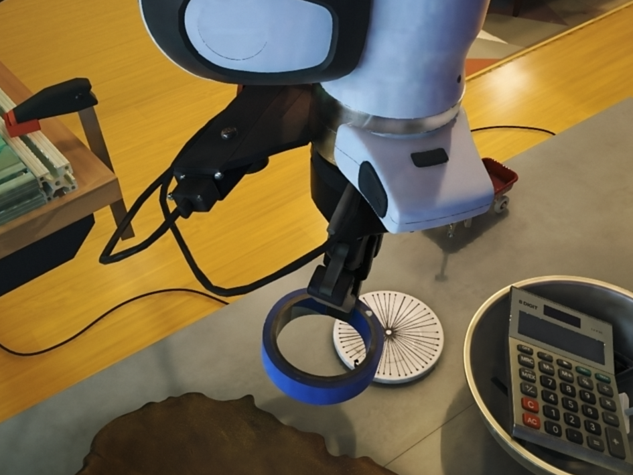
pixel 467,226 range from camera (m) = 0.748
closest between pixel 368,116 and the blue tape roll @ 305,389 = pixel 368,116
depth reading for the grey calculator @ 558,366 (m) = 0.552
farther one between pixel 624,173 and pixel 433,110 = pixel 624,173
more distant of pixel 250,126 / pixel 593,323 = pixel 593,323
depth to pixel 31,136 (m) = 0.766
